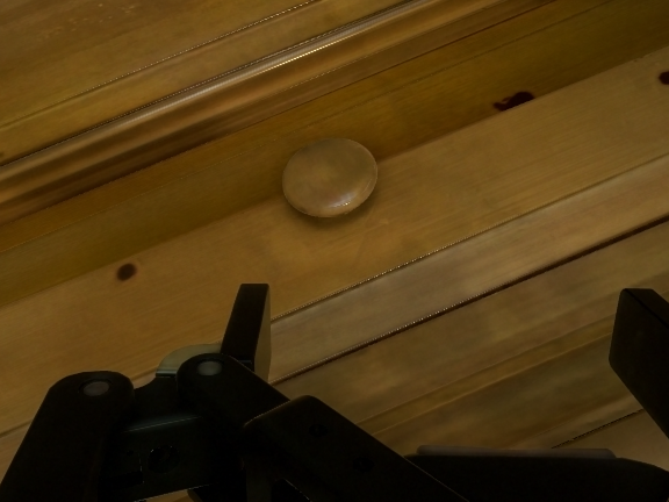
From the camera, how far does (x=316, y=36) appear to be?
37.3 centimetres

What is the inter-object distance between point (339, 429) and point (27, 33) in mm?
422

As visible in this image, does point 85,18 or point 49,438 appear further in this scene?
point 85,18

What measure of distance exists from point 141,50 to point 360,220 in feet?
0.627

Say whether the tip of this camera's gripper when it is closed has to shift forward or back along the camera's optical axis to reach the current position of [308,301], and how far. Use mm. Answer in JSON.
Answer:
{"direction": "forward", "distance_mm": 110}

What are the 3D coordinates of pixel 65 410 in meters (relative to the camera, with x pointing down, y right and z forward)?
(0.025, -0.043, 0.097)

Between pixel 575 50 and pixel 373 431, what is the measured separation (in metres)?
0.231

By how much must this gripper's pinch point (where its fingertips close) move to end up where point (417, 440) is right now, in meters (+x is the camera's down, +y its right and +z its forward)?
(0.052, 0.001, 0.044)

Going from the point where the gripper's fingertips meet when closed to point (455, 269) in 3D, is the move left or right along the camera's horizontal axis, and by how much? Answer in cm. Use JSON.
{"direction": "right", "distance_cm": 2.7}

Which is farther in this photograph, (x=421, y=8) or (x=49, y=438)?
(x=421, y=8)

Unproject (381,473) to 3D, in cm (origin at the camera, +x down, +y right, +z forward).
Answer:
(2.8, 0.6, 7.9)

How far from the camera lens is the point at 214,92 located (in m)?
0.348

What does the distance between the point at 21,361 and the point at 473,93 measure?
0.860 ft

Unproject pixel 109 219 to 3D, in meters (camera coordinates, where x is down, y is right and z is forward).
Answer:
(-0.017, -0.119, 0.326)

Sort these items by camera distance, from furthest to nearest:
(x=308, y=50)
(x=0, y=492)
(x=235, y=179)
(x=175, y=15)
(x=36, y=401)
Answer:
(x=175, y=15), (x=308, y=50), (x=235, y=179), (x=36, y=401), (x=0, y=492)

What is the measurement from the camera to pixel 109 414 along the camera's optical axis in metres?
0.097

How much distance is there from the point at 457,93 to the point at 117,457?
0.277 m

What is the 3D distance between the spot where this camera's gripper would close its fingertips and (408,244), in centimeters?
11.9

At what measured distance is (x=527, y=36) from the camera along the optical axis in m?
0.346

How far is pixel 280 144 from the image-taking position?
0.334 metres

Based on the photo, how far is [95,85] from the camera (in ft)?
1.219

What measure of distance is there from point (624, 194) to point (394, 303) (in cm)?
11.6

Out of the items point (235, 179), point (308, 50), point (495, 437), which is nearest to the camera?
point (495, 437)

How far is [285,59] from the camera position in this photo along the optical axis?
35.0cm

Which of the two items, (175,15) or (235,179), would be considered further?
(175,15)

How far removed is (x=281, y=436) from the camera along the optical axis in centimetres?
8.6

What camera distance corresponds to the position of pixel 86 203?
342 mm
